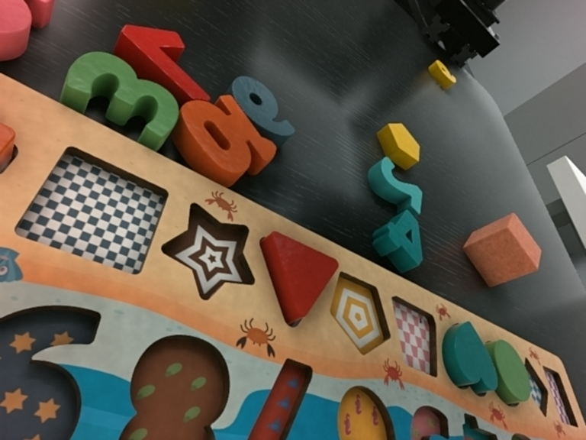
Tell me the distance from the camera to the orange cube at (x=487, y=245). Roughly is fine.
27 cm.
Distance of the orange cube at (x=487, y=245) relative to the spot at (x=98, y=364)? Roughly is fine.
26 cm.
How far is the spot at (x=33, y=224) from where the picture was taken? Roughly is fine.
11 cm.
Please report the distance between the lens and the spot at (x=192, y=427). Roughly is fine.
11 cm.
